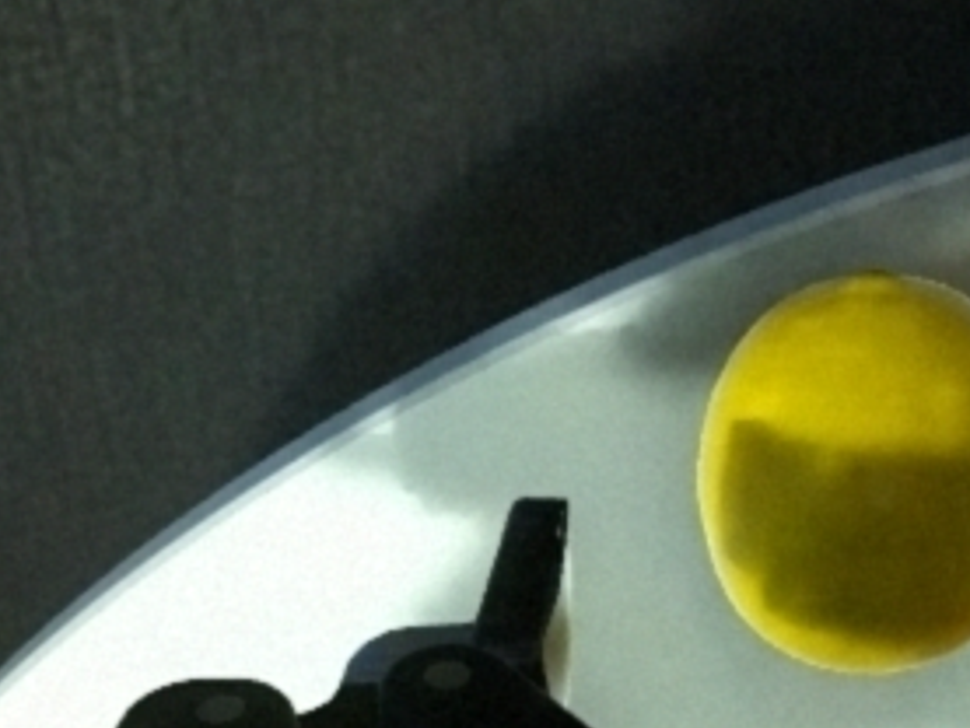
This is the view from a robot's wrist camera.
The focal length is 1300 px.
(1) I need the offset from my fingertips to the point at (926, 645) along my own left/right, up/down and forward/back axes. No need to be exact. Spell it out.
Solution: right one centimetre, down two centimetres and forward one centimetre
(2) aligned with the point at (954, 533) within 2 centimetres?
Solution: yes
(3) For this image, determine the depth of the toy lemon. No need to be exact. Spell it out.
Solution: seventeen centimetres
